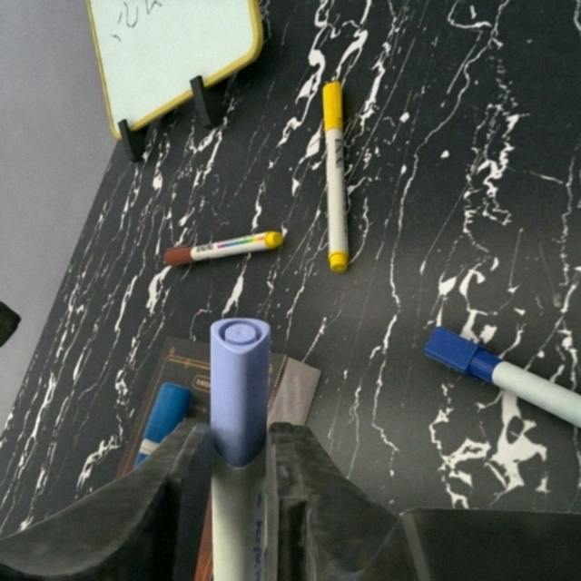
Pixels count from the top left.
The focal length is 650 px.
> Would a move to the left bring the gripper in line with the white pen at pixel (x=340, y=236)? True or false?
False
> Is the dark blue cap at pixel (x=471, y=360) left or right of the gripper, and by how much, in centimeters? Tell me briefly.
About 7.9 centimetres right, I think.
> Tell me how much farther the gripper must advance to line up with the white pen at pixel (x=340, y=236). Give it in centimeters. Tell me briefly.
18.9 centimetres forward.
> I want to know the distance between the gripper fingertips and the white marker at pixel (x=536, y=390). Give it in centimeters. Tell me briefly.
Around 12.8 centimetres to the white marker at pixel (x=536, y=390).
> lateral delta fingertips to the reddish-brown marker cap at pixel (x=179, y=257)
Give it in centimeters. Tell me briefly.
7.6 centimetres left, approximately.
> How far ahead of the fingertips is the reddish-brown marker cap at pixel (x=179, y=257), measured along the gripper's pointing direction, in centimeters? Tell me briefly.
28.6 centimetres from the fingertips.
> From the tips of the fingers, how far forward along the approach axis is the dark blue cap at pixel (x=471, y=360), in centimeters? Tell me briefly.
7.9 centimetres.
